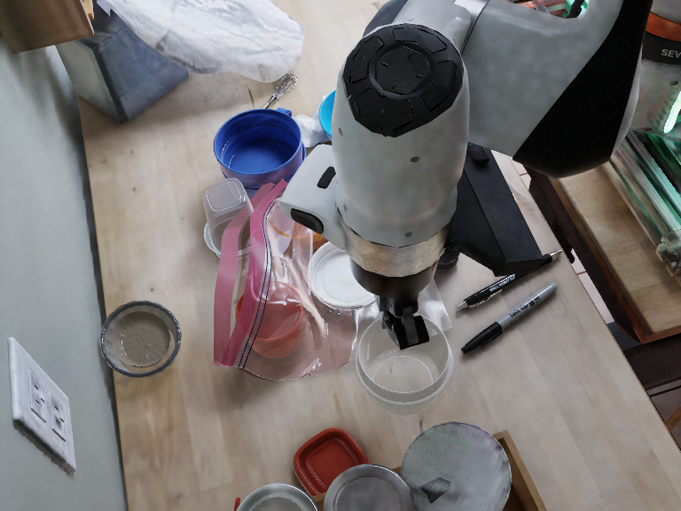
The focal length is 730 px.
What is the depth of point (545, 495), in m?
0.700
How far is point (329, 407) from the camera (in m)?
0.765
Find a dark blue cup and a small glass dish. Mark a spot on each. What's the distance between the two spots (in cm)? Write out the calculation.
Dark blue cup: at (252, 149), depth ≈ 93.8 cm
Small glass dish: at (146, 342), depth ≈ 81.5 cm
Offset in the image plane ≈ 25.4 cm
Depth offset = 93.8 - 81.5 = 12.3 cm
Distance = √(offset in the image plane² + depth offset²) = √(25.4² + 12.3²) = 28.2 cm
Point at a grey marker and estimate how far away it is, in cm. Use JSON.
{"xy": [527, 307], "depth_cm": 80.5}
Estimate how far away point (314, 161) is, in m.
0.573
